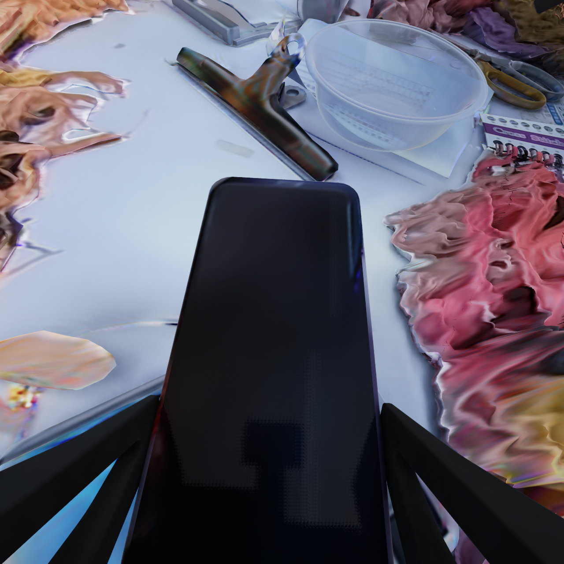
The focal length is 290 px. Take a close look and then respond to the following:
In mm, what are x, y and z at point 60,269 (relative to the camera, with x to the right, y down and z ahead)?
(-195, -11, 253)

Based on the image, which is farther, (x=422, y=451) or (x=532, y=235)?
(x=532, y=235)

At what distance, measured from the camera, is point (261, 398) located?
0.349 feet

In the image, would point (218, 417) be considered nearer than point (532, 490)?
Yes

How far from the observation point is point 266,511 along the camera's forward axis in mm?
91

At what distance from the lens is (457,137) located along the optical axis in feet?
1.13

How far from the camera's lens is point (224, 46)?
43.9 centimetres

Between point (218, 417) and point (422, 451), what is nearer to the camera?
point (422, 451)

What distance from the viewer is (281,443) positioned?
0.326 feet

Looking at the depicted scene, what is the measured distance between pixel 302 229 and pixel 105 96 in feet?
1.30

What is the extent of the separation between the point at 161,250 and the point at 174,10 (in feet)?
1.63

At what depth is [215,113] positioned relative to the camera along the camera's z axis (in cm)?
36.2

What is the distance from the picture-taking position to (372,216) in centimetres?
28.9

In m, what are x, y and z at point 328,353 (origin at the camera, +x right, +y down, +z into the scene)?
(0.019, 0.028, 0.115)

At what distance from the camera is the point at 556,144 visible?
1.096ft

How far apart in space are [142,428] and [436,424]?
7.30 inches

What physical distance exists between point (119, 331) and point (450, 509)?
0.23 m
